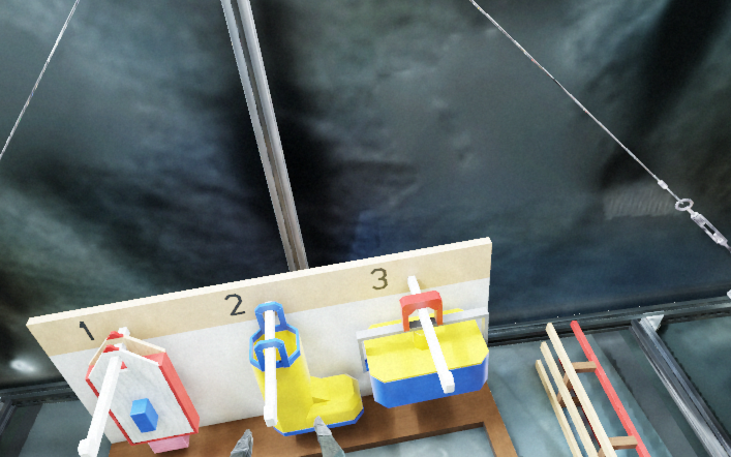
[request] Which has the lower depth value, point (313, 4) or point (589, 366)?
[reply] Point (313, 4)
[request] At what distance from the camera does the toy seen at (428, 387) appear? I need it in centimetres.
[reply] 52.9 centimeters
[request] How far off is point (690, 107) from whoever took this picture? I need it in centimetres.
[reply] 54.7 centimeters
